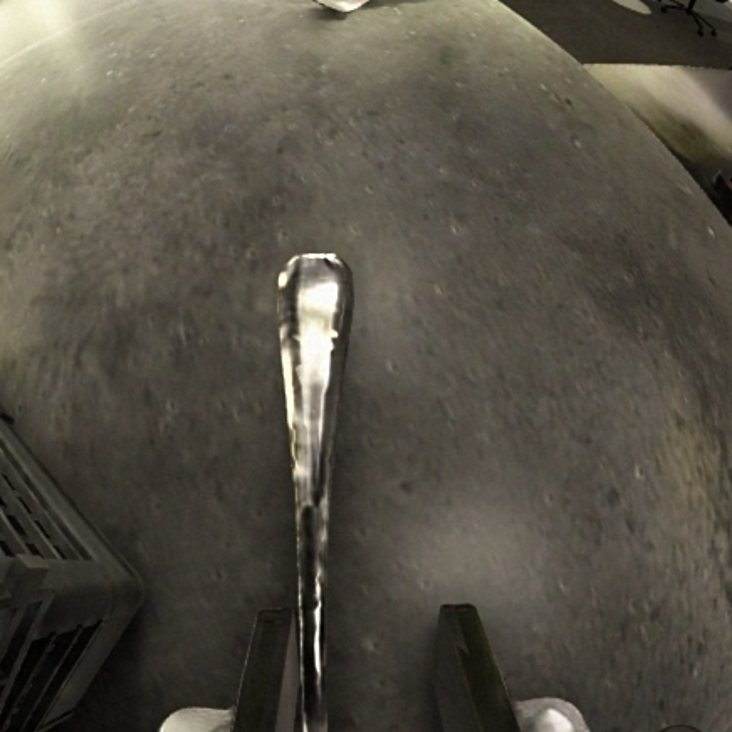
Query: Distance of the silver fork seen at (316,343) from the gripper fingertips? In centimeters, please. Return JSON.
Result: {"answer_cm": 7.0}
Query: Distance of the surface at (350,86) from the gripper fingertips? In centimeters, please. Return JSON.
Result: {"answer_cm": 18.4}
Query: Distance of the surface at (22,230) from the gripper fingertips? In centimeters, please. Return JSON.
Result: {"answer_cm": 16.9}
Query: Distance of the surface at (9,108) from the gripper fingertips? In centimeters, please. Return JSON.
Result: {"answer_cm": 27.8}
